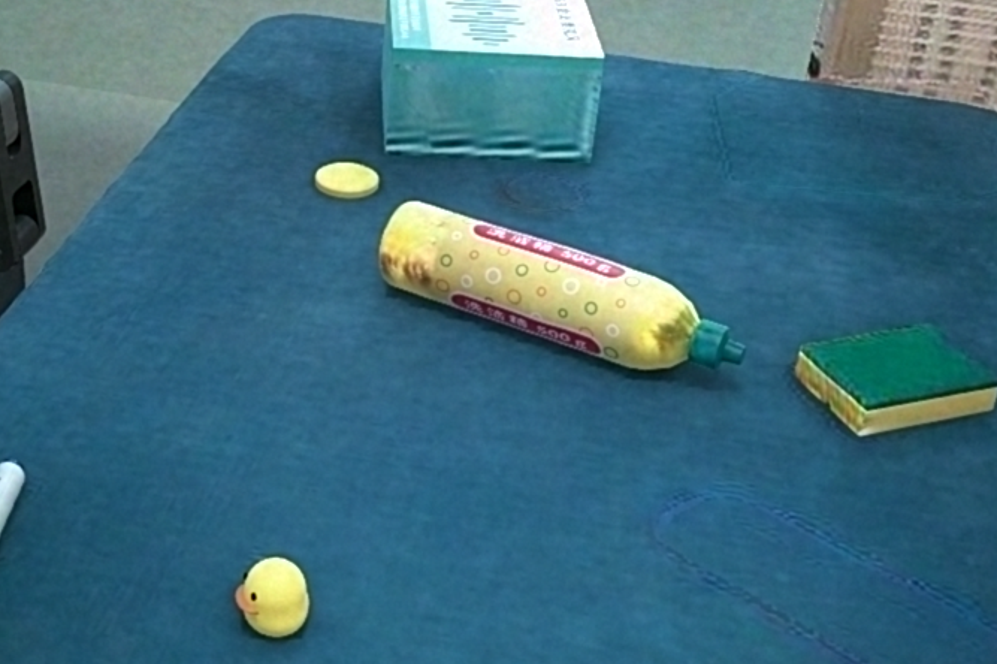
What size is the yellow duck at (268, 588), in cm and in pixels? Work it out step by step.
Physical span ≈ 3.7 cm
Edge pixels: (255, 565), (294, 631)
Span in pixels = √((294 − 255)² + (631 − 565)²) = 77 px
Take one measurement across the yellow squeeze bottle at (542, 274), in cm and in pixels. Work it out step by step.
Physical span ≈ 5.9 cm
Edge pixels: (523, 330), (553, 244)
Span in pixels = √((553 − 523)² + (330 − 244)²) = 91 px
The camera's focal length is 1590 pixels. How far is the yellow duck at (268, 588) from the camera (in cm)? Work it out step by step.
Depth = focal length × physical span / span in pixels = 1590 × 3.7 / 77 = 76.4 cm
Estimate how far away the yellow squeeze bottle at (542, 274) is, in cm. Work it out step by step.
Depth = focal length × physical span / span in pixels = 1590 × 5.9 / 91 = 103.1 cm
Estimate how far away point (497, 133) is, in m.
1.26
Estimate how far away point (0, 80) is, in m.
0.49
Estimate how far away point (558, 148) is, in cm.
126.7
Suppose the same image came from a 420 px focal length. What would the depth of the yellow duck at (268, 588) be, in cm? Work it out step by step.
Depth = focal length × physical span / span in pixels = 420 × 3.7 / 77 = 20.2 cm
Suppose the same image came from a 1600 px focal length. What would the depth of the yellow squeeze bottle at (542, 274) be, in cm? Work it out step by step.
Depth = focal length × physical span / span in pixels = 1600 × 5.9 / 91 = 103.7 cm
